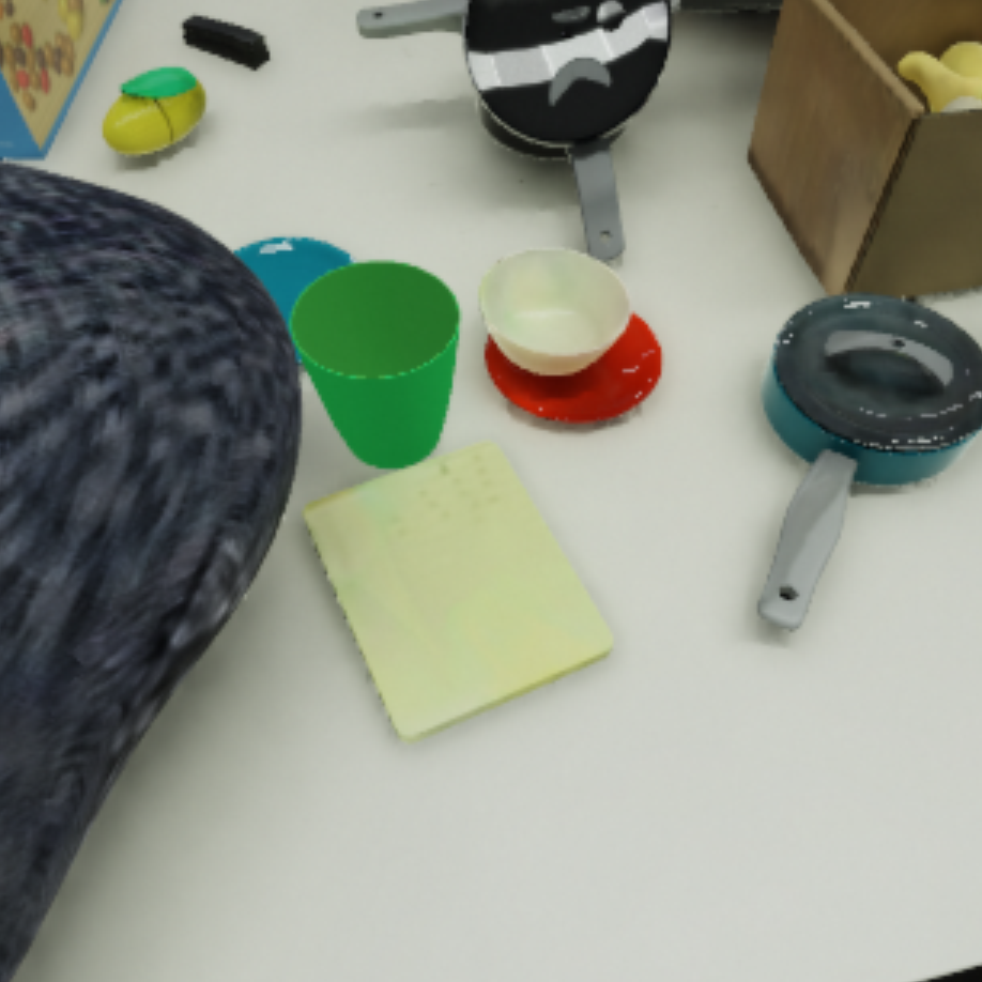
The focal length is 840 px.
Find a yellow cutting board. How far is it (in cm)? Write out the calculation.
Location: (447, 646)
Edges: (350, 628), (554, 539)
Size in pixels = √((554 − 350)² + (628 − 539)²) = 223 px
Physical size ≈ 10.7 cm
Distance from the camera = focal length × physical size ÷ size in pixels = 840 × 10.7 ÷ 223 = 40.3 cm
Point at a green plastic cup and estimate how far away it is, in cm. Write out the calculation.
Location: (386, 412)
Edges: (349, 265), (433, 449)
Size in pixels = √((433 − 349)² + (449 − 265)²) = 202 px
Physical size ≈ 9.5 cm
Distance from the camera = focal length × physical size ÷ size in pixels = 840 × 9.5 ÷ 202 = 39.5 cm
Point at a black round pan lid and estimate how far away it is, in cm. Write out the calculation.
Location: (595, 49)
Edges: (466, 57), (647, 98)
Size in pixels = √((647 − 466)² + (98 − 57)²) = 186 px
Physical size ≈ 11.0 cm
Distance from the camera = focal length × physical size ÷ size in pixels = 840 × 11.0 ÷ 186 = 49.7 cm
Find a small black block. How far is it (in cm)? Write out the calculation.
Location: (232, 46)
Edges: (183, 24), (269, 56)
Size in pixels = √((269 − 183)² + (56 − 24)²) = 92 px
Physical size ≈ 7.2 cm
Distance from the camera = focal length × physical size ÷ size in pixels = 840 × 7.2 ÷ 92 = 65.7 cm
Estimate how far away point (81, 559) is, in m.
0.25
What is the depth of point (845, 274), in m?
0.48
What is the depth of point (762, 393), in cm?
45.9
